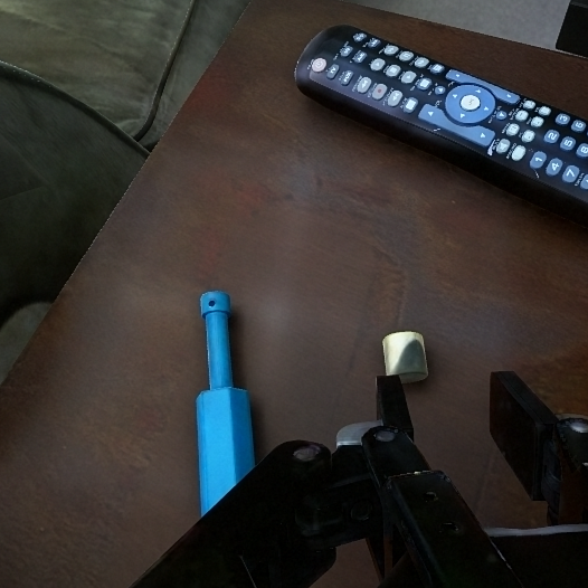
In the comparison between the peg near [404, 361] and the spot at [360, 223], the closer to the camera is the peg near [404, 361].
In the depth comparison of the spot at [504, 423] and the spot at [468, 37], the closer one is the spot at [504, 423].
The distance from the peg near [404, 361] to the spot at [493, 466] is 0.060m.
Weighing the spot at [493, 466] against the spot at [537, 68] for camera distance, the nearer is the spot at [493, 466].
